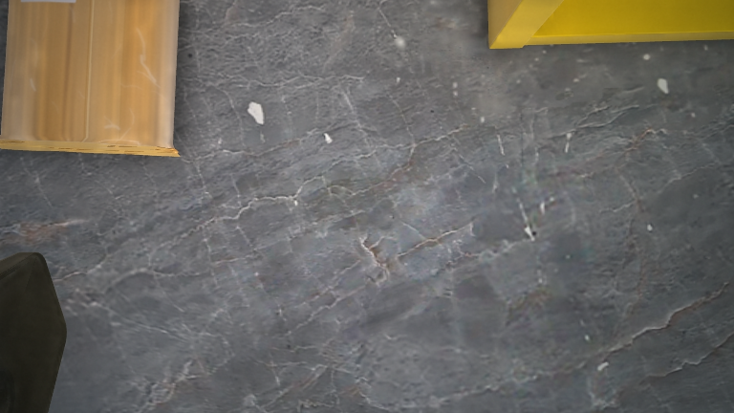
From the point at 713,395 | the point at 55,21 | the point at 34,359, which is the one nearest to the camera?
the point at 34,359

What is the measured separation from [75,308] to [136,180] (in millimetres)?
65

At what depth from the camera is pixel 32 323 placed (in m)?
0.086

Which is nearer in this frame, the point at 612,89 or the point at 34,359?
the point at 34,359

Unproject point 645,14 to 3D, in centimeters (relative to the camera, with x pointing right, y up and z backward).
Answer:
(12.0, 8.3, -31.1)

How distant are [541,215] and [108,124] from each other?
0.193m

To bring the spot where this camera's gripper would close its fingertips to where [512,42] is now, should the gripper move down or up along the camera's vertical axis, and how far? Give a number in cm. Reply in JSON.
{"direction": "up", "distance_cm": 8.3}

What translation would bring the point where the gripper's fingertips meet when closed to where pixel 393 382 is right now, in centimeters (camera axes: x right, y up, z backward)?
(0.7, -6.9, -23.5)

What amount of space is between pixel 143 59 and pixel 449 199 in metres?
0.146

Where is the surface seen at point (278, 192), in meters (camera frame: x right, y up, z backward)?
(-0.040, 0.006, -0.329)

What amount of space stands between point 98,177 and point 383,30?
146 mm

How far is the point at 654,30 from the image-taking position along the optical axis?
0.311m

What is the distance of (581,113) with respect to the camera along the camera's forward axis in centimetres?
32.8

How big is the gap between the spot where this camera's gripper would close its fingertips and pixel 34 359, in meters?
0.045

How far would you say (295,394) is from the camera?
1.077 feet

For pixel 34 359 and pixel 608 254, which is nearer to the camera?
pixel 34 359

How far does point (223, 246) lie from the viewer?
0.329 meters

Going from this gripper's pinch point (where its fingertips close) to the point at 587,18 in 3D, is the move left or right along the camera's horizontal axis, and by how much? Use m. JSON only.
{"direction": "right", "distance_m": 0.090}

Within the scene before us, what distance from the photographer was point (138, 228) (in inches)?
12.98

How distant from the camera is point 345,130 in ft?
1.079

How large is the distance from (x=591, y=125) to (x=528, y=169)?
0.113 ft

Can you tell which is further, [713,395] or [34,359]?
[713,395]

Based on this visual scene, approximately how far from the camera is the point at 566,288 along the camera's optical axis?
32.7 centimetres

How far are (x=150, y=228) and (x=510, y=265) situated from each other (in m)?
0.165

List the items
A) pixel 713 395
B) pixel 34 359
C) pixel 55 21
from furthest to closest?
pixel 713 395 → pixel 55 21 → pixel 34 359

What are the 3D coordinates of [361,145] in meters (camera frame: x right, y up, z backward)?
(-0.002, 0.028, -0.329)

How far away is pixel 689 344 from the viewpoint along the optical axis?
32.6 centimetres
